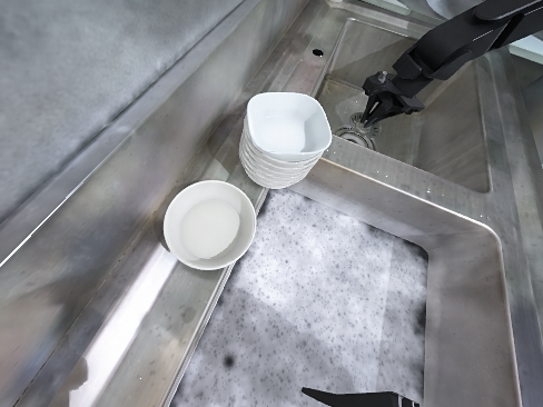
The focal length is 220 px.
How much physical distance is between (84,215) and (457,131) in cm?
63.6

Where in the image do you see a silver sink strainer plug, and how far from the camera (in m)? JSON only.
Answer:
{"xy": [371, 132], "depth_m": 0.540}

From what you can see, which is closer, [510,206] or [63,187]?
[63,187]

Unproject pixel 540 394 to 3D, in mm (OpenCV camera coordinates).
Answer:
(256, 180, 274)

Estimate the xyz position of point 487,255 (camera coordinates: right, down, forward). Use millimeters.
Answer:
(282, 62, 342)

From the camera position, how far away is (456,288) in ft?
1.202

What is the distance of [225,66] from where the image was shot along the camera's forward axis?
0.799 feet

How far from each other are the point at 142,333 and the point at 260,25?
40.0 cm

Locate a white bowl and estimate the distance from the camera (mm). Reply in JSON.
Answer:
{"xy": [303, 121], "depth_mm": 261}

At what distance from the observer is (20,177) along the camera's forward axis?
112mm

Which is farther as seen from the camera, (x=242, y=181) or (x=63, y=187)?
(x=242, y=181)

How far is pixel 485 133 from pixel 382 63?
316 mm

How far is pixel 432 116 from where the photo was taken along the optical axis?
0.602 m

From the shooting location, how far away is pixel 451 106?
0.544 meters

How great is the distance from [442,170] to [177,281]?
530mm

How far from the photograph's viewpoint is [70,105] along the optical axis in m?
0.118

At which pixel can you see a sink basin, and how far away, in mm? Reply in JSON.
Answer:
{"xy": [458, 375], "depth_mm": 323}

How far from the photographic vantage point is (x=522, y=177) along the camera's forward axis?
1.270 feet

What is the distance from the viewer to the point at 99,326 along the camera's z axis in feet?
0.652

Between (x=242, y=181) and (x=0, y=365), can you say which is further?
(x=242, y=181)
